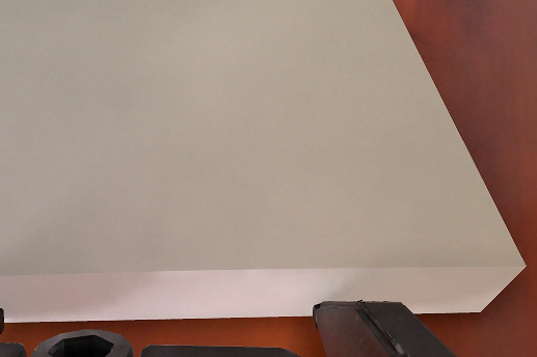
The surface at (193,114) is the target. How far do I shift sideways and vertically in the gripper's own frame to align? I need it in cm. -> 1 centimeter to the right and 4 centimeters up
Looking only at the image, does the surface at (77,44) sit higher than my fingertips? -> yes
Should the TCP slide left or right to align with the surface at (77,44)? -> left
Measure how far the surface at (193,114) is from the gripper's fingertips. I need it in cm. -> 5 centimeters
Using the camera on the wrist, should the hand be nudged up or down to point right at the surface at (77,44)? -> up
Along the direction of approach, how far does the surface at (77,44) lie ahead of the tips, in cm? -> 5 centimeters
